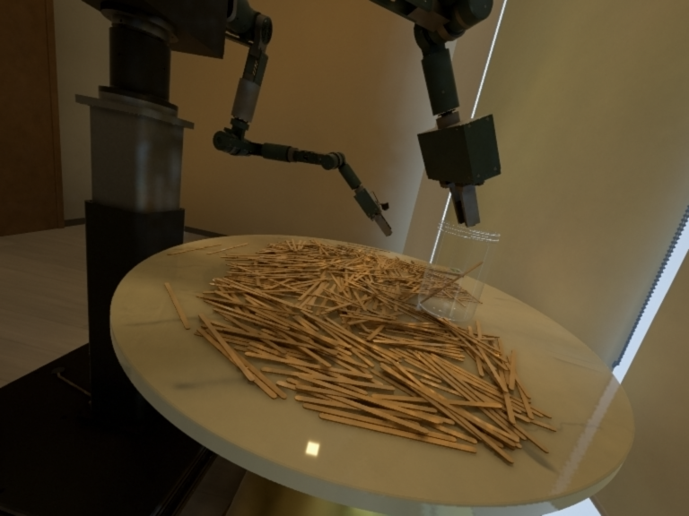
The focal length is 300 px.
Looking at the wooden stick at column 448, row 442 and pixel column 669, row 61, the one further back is pixel column 669, row 61.
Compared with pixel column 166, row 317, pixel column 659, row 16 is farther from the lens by 17 cm.
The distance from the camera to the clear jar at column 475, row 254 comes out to 48 cm.
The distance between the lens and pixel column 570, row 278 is 61 cm.
